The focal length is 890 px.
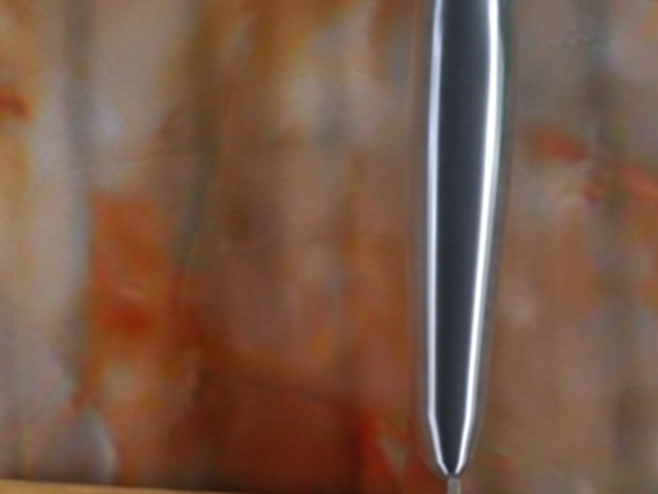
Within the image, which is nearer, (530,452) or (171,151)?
(530,452)

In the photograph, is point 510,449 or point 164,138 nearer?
point 510,449

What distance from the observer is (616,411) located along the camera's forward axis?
0.808 feet

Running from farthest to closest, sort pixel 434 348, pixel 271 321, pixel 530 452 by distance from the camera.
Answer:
1. pixel 271 321
2. pixel 530 452
3. pixel 434 348

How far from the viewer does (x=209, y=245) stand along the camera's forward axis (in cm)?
27.6

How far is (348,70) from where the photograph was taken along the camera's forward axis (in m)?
0.279

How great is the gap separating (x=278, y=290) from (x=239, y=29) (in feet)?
0.274

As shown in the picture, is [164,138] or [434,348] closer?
[434,348]

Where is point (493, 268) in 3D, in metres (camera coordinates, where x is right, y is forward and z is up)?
(0.030, 0.163, -0.004)

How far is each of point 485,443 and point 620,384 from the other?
42 millimetres

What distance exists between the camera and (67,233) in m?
0.284

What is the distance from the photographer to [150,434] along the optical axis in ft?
0.877

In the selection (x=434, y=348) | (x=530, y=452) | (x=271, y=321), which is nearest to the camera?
(x=434, y=348)

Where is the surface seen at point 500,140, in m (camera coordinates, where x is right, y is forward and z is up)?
(0.032, 0.164, 0.020)

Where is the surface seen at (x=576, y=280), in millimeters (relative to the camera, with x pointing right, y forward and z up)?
(72, 255, -10)

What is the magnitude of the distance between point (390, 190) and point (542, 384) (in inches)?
2.89

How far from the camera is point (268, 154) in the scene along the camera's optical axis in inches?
10.96

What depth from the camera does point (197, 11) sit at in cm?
29.1

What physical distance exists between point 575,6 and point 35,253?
182mm

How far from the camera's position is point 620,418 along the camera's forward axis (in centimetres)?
24.6

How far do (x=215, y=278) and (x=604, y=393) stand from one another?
0.395 ft

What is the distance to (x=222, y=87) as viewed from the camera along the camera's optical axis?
0.935 ft

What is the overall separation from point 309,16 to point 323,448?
0.133 metres
